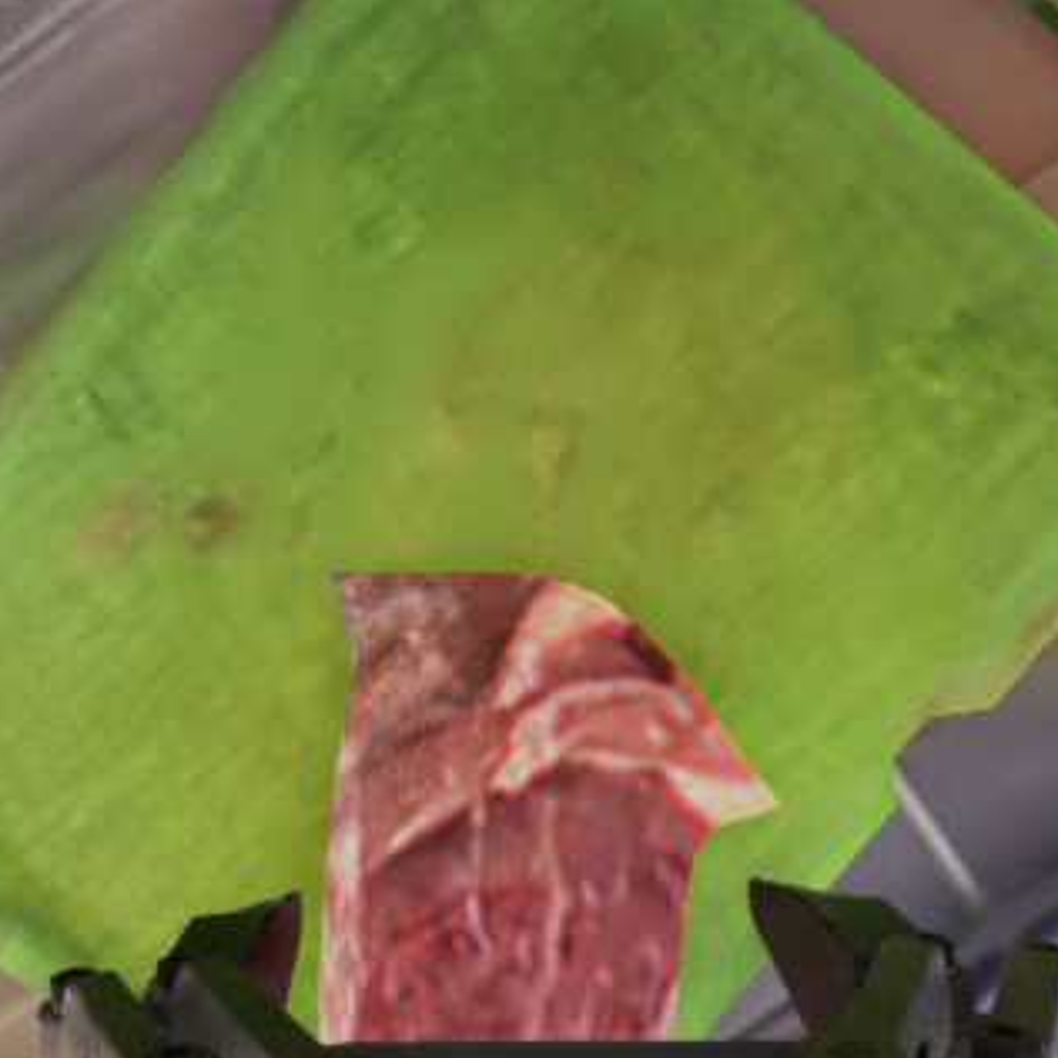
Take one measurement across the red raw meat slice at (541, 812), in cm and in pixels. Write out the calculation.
Real span ≈ 8.1 cm
Edge pixels: (331, 805), (739, 820)
Span in pixels = √((739 - 331)² + (820 - 805)²) = 408 px
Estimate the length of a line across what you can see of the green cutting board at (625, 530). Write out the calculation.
Real span ≈ 18.9 cm
Edge pixels: (174, 156), (897, 755)
Span in pixels = √((897 - 174)² + (755 - 156)²) = 939 px
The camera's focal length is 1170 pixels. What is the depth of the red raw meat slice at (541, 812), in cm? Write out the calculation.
Depth = focal length · real span / span in pixels = 1170 · 8.1 / 408 = 23.2 cm
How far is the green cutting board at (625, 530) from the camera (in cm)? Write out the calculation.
Depth = focal length · real span / span in pixels = 1170 · 18.9 / 939 = 23.5 cm
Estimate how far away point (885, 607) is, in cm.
23.4
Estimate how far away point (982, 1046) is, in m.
0.106
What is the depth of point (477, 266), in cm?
23.4
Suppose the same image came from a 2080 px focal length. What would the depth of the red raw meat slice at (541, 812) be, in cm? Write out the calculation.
Depth = focal length · real span / span in pixels = 2080 · 8.1 / 408 = 41.3 cm
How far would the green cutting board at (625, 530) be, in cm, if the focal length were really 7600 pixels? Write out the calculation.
Depth = focal length · real span / span in pixels = 7600 · 18.9 / 939 = 153.0 cm
